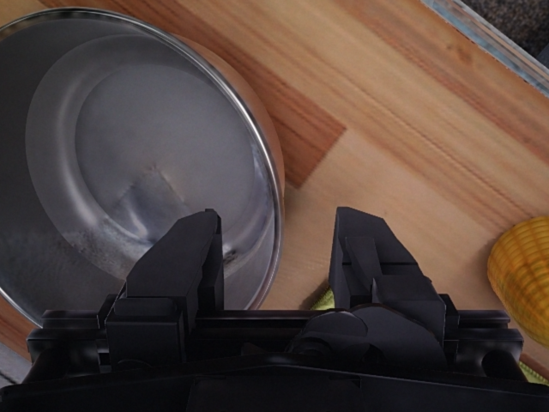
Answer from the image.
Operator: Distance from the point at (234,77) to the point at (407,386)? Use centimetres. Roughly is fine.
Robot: 11 cm
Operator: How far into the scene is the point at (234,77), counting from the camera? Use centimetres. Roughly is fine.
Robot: 17 cm
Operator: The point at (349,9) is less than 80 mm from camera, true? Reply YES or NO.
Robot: NO
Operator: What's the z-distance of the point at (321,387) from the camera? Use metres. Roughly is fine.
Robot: 0.09 m
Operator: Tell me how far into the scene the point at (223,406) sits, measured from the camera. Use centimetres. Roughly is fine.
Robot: 8 cm
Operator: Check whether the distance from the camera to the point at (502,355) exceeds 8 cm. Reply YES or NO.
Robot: YES
